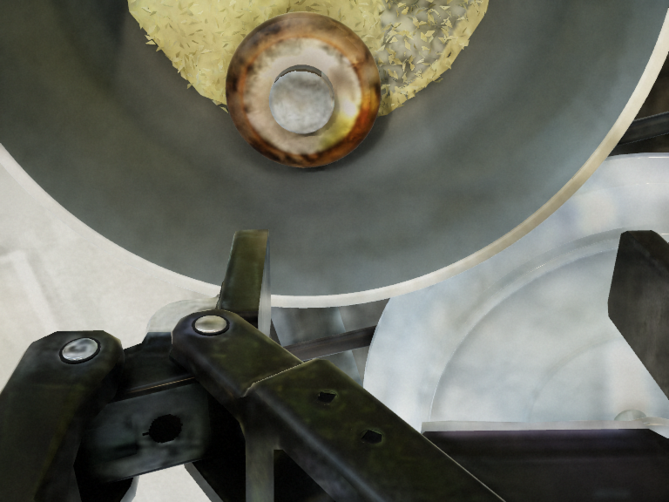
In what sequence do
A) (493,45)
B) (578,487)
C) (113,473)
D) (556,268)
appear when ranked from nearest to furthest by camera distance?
(578,487) < (113,473) < (493,45) < (556,268)

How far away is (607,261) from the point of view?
1.024 ft

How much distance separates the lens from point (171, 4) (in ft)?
0.943

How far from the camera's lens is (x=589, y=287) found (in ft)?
1.041

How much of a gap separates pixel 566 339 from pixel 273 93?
0.550 feet

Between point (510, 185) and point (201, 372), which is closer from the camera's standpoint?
point (201, 372)

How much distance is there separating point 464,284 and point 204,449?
0.221 m

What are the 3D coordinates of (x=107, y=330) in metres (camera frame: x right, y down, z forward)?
(-0.126, 0.044, 0.416)

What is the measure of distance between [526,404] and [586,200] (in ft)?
0.322

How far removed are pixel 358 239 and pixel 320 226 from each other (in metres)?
0.020

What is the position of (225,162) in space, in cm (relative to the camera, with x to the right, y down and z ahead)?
(-4.4, -3.6, 30.3)

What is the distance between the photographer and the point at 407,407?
0.349m

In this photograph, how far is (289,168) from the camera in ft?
1.010

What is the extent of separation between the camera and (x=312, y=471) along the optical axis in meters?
0.086

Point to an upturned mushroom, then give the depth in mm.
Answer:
[306, 63], 272 mm

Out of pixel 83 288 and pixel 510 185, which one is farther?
pixel 83 288

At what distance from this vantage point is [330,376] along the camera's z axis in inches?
3.76

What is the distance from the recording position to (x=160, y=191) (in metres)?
0.263
